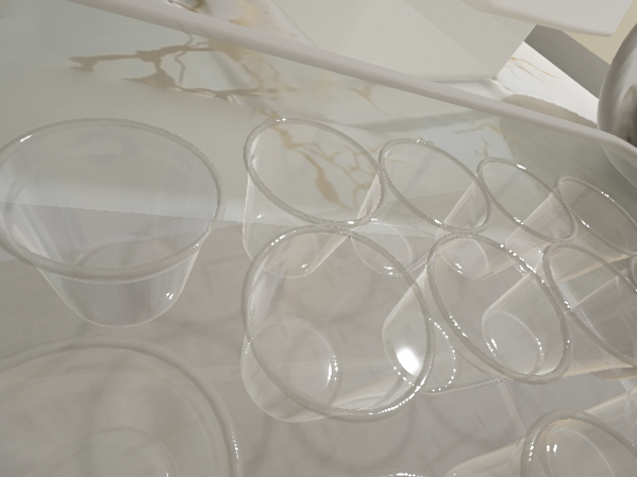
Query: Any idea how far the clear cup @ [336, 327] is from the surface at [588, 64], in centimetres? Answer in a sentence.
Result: I get 98.4 centimetres.
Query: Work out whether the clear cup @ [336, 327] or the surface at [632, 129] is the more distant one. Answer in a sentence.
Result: That would be the surface at [632, 129].
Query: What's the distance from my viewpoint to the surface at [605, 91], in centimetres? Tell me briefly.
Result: Roughly 30.3 centimetres.
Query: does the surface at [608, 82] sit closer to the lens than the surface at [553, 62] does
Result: yes
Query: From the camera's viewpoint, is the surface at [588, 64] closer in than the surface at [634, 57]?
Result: no
